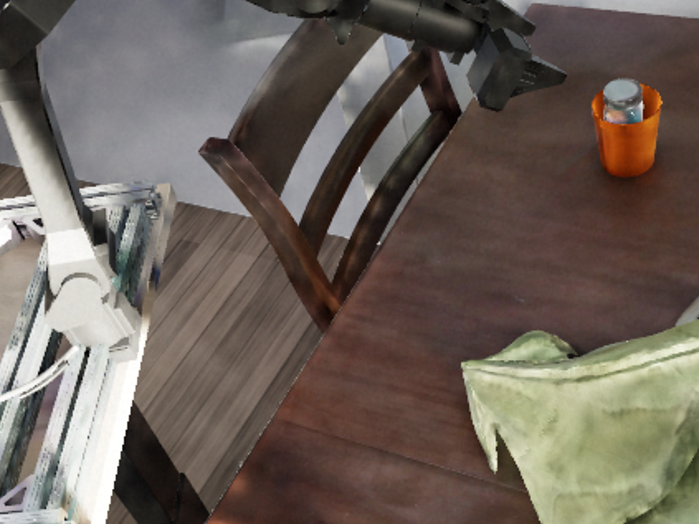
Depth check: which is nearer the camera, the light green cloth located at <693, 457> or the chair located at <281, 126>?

Going with the light green cloth.

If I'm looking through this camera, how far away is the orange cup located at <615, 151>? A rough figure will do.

42 inches, roughly.

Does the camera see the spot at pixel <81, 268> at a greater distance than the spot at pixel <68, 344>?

no

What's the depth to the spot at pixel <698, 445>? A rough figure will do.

About 31 inches.

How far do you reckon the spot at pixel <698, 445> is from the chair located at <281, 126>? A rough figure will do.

It's about 22 inches.

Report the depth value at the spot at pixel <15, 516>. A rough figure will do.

It's 35 inches away.

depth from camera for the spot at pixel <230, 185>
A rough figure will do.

About 39 inches from the camera.

